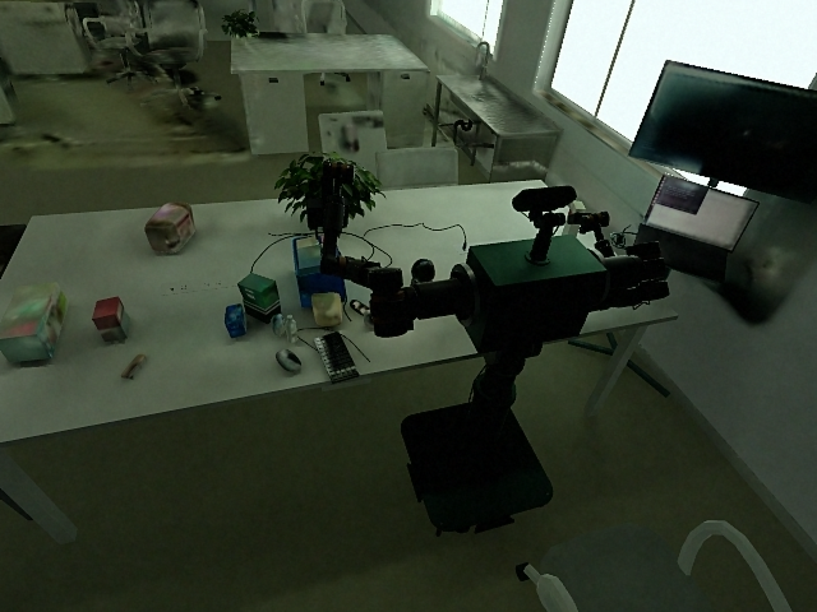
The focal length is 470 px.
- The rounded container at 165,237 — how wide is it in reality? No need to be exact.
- 0.2 metres
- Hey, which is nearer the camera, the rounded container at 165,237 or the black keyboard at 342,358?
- The black keyboard
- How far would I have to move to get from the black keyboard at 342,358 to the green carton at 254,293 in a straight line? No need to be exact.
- 0.4 metres
